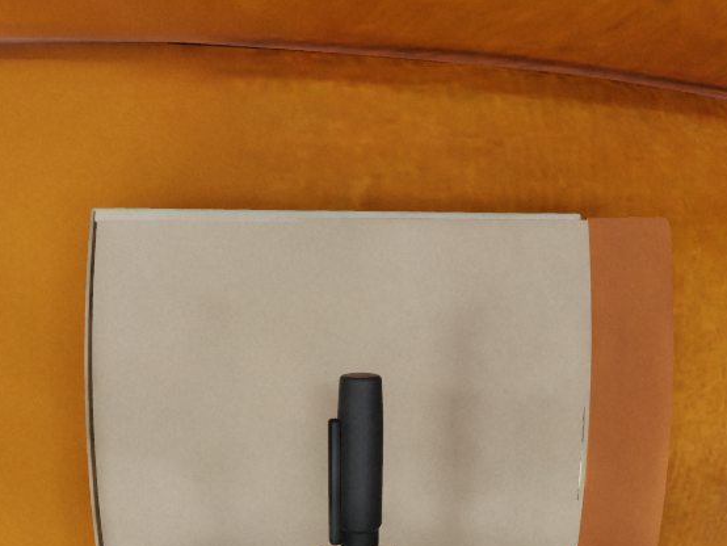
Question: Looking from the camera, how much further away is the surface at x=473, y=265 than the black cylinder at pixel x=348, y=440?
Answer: 0.078 metres.

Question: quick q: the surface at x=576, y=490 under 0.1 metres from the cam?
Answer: No.

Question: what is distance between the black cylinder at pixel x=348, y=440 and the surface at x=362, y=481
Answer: 0.014 metres.

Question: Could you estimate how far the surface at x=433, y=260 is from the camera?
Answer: 0.235 metres.

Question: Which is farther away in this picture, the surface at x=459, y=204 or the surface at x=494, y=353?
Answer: The surface at x=459, y=204.

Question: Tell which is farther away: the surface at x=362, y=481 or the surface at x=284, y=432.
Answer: The surface at x=284, y=432.

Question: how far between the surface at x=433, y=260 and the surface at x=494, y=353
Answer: 0.051 metres.

